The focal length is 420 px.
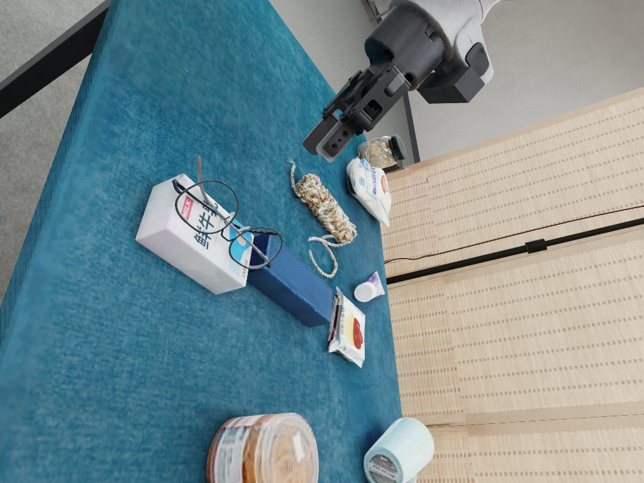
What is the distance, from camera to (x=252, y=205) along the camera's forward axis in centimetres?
53.9

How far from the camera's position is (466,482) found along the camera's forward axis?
114.6 cm

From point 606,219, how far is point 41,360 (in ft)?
4.854

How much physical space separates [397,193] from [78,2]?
1284mm

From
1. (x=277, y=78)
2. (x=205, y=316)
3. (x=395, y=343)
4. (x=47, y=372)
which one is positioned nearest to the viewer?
(x=47, y=372)

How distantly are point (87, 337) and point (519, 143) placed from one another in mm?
1588

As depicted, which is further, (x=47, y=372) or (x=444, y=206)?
(x=444, y=206)

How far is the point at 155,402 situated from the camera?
337mm

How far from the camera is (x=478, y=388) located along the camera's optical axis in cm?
125.5

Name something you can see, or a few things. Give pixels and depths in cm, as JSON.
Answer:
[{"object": "striped jar", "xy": [239, 455], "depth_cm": 35.2}, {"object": "blue box", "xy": [258, 279], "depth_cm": 47.6}, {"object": "light blue mug", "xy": [413, 452], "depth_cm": 61.1}, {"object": "metal eyeglasses", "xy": [258, 244], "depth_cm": 40.7}, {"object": "white bag", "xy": [362, 184], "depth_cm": 84.4}]

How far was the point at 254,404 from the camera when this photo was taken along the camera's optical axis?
1.444 feet

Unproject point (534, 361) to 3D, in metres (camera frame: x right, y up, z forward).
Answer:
(0.618, -0.348, 1.215)

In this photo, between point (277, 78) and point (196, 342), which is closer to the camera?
point (196, 342)

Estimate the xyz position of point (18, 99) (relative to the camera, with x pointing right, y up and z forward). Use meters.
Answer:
(-0.611, 0.285, 0.842)

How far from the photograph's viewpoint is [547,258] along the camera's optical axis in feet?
4.350

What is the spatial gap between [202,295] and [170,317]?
48 millimetres

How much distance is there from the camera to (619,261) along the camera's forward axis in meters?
1.225

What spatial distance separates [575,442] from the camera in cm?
108.1
